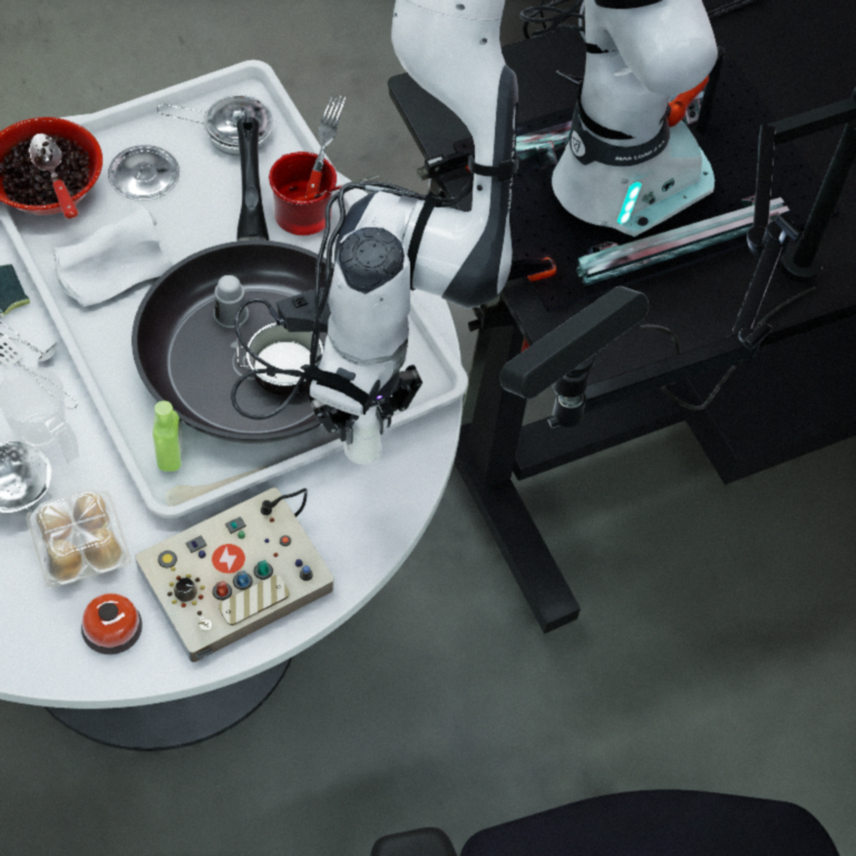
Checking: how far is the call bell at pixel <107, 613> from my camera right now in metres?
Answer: It's about 1.9 meters away.
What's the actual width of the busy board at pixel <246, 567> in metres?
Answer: roughly 0.2 meters
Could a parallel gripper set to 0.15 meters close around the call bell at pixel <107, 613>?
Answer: yes
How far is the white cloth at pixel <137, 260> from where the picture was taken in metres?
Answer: 2.2 meters, roughly.
